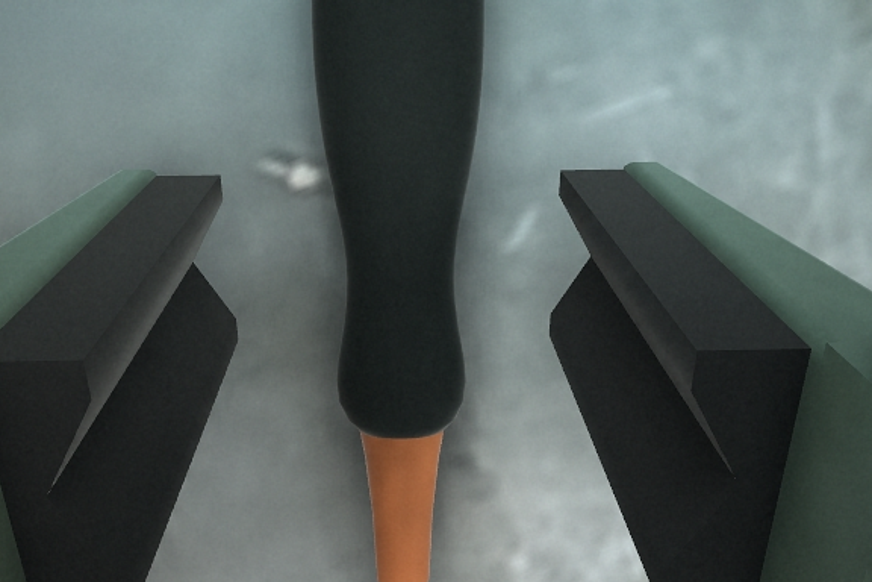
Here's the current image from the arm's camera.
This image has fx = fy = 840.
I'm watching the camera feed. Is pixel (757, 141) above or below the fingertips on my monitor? Above
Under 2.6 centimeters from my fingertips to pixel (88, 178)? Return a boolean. False
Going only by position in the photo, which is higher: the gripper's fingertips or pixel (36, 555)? The gripper's fingertips
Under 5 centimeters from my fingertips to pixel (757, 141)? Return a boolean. False
